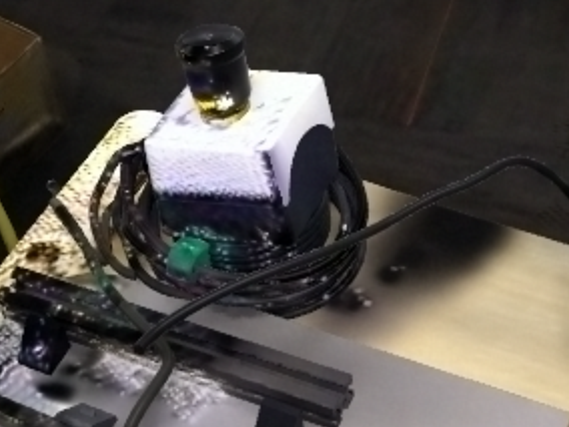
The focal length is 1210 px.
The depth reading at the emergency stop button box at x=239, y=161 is 61.4 centimeters.
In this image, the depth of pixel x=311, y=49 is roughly 205.1 centimeters.
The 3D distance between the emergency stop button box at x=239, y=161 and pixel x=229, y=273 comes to 6.7 centimeters.
